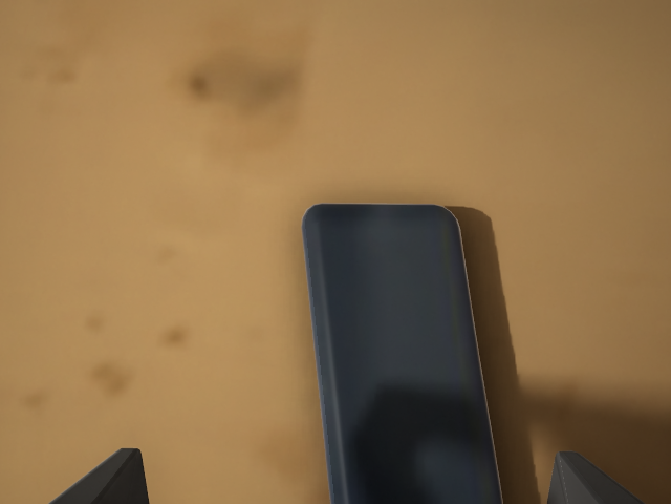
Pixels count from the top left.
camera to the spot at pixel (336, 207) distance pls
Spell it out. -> Sixteen centimetres
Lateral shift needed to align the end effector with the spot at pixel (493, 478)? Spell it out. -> Right: three centimetres
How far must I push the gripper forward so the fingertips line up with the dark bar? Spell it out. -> Five centimetres
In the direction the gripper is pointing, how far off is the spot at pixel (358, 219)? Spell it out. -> Seven centimetres
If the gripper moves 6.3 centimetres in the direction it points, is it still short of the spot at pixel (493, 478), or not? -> No
